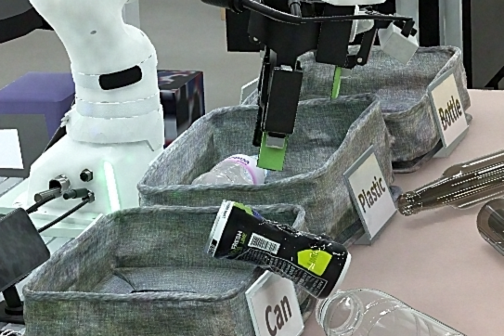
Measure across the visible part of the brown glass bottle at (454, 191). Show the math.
True size ≈ 4.8 cm
Opposite edges: (447, 169), (460, 209)
Apparent size = √((460 − 447)² + (209 − 169)²) = 42 px
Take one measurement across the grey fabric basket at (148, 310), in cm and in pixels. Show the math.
True size ≈ 21.6 cm
Opposite edges: (22, 292), (245, 296)
Apparent size = √((245 − 22)² + (296 − 292)²) = 223 px
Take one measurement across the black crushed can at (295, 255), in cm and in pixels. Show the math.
True size ≈ 13.4 cm
Opposite edges: (213, 223), (344, 275)
Apparent size = √((344 − 213)² + (275 − 223)²) = 141 px
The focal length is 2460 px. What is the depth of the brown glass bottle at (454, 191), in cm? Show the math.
Distance = focal length × true size ÷ apparent size = 2460 × 4.8 ÷ 42 = 281.1 cm
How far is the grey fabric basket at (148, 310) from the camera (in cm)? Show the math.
Distance = focal length × true size ÷ apparent size = 2460 × 21.6 ÷ 223 = 238.3 cm
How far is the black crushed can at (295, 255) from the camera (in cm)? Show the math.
Distance = focal length × true size ÷ apparent size = 2460 × 13.4 ÷ 141 = 233.8 cm
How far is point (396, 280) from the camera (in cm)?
256.9
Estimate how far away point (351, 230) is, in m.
2.718
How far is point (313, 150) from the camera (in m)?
2.904
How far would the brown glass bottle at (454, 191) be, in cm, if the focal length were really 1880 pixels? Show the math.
Distance = focal length × true size ÷ apparent size = 1880 × 4.8 ÷ 42 = 214.9 cm
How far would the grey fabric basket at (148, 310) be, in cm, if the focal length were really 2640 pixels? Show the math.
Distance = focal length × true size ÷ apparent size = 2640 × 21.6 ÷ 223 = 255.7 cm
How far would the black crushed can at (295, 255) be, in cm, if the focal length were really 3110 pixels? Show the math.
Distance = focal length × true size ÷ apparent size = 3110 × 13.4 ÷ 141 = 295.6 cm
